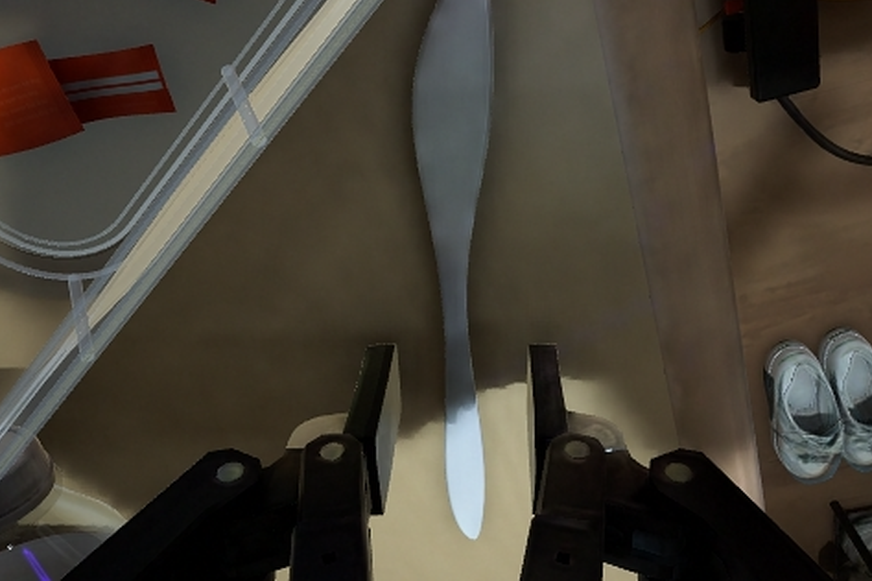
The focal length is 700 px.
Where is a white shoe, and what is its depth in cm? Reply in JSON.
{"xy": [817, 449], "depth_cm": 106.3}
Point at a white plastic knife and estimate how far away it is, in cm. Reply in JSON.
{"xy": [465, 2], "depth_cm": 15.2}
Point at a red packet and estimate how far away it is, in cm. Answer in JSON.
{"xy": [35, 115], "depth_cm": 15.8}
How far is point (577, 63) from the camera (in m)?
0.16
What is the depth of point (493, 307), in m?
0.19
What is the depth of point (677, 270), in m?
0.18
